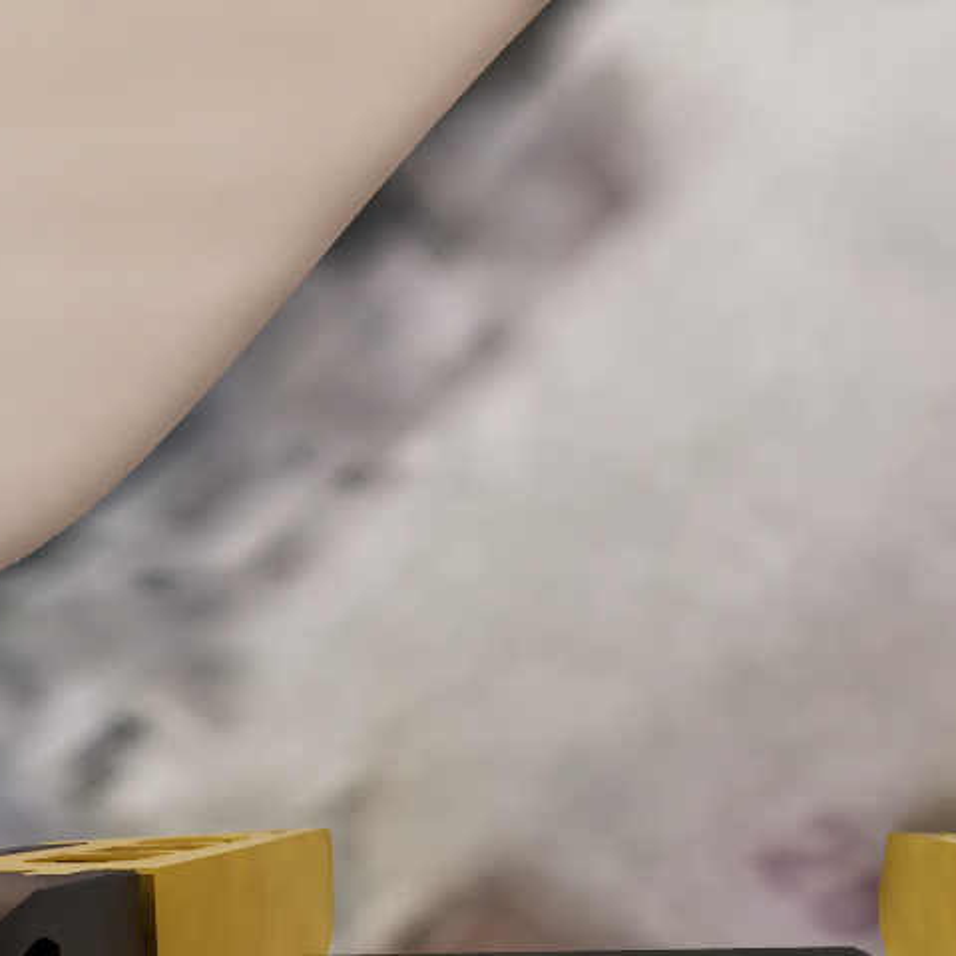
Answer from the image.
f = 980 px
(1) How far up or down in the gripper frame must the TCP shift to be aligned with the surface at 558,917 (millimeters)? Reply in plain English.
Solution: Move 8 millimetres down.
(2) What is the depth gap between the gripper fingertips and the surface at 576,911, along the approach direction only (millimeters)? Reply in plain English.
Solution: 8 millimetres more.
(3) The surface at 576,911 sideways from the fingers: how far (millimeters)? Reply in plain English.
Solution: That's 4 millimetres left.
(4) What's the z-distance of the surface at 558,917 from the camera (millimeters)? Reply in plain English.
Solution: Roughly 142 millimetres.
(5) Which direction and how far sideways to align the fingertips with the surface at 558,917 (millimeters)? Reply in plain English.
Solution: Maybe 7 millimetres left.
(6) What's the vertical misalignment between the gripper heading and the surface at 576,911, seen in the wrist cam (millimeters)? Reply in plain English.
Solution: Roughly 7 millimetres down.
